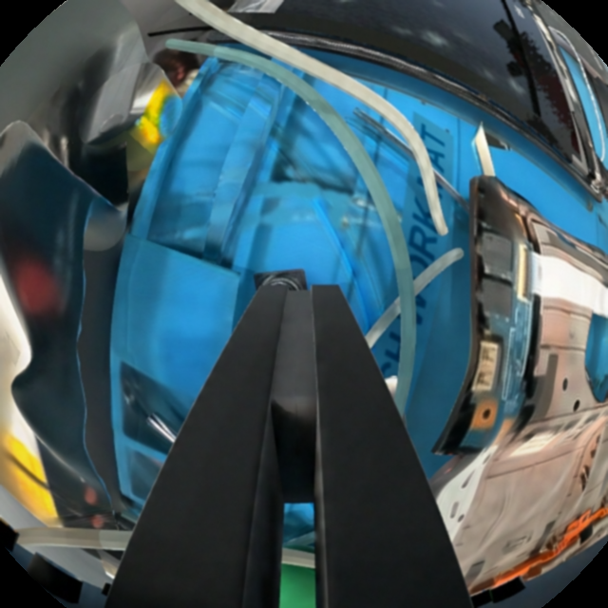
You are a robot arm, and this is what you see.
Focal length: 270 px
- the black screen bezel at <546, 125> z distance from camera: 6.9 cm
- more remote of the point at <431, 145> and the grey-green cable at <375, 190>: the point at <431, 145>
- the thin metal screwdriver at <403, 145> camera range: 8.6 cm
- distance the point at <454, 238> to the thin metal screwdriver at <403, 145>: 4.2 cm
